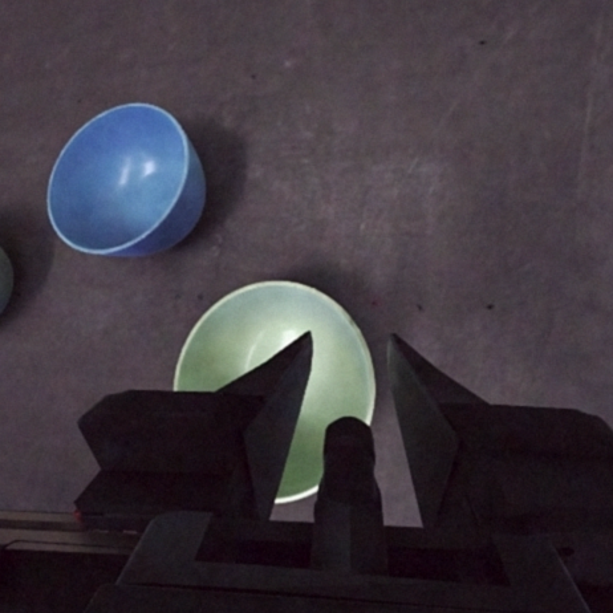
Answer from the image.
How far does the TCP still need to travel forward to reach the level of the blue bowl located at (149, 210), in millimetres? Around 178 mm forward.
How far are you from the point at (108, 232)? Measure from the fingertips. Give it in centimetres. 27.4 cm away.
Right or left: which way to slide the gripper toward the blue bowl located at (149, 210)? Left for the blue bowl located at (149, 210).
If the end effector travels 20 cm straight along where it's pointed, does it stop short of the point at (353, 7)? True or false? true
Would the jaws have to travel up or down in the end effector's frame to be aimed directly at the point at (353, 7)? It's up in the gripper's frame.
